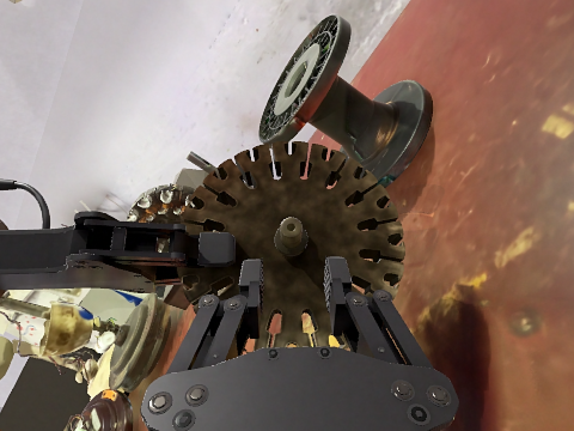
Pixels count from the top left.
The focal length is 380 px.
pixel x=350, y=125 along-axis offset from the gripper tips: 24 centimeters
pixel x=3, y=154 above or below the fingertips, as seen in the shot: above
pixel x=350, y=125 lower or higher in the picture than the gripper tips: higher
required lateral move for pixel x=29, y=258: left
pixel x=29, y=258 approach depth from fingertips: 3 centimeters
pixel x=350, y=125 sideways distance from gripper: right: 6 centimeters
